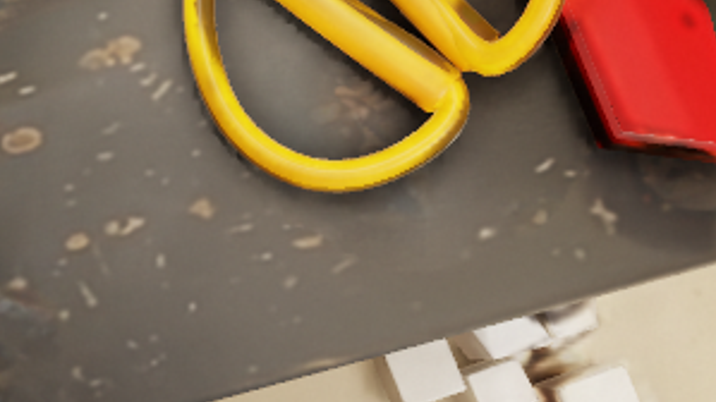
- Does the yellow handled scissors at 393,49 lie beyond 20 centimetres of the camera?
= yes
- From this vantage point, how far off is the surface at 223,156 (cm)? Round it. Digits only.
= 29
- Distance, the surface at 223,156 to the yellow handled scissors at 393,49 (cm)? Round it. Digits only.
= 5
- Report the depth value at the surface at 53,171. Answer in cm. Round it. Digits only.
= 28
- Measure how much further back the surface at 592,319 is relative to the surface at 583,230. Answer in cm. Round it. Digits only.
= 66
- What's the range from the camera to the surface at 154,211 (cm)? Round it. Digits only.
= 29
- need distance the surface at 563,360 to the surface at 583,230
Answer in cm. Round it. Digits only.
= 76
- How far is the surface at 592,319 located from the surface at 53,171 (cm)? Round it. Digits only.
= 74
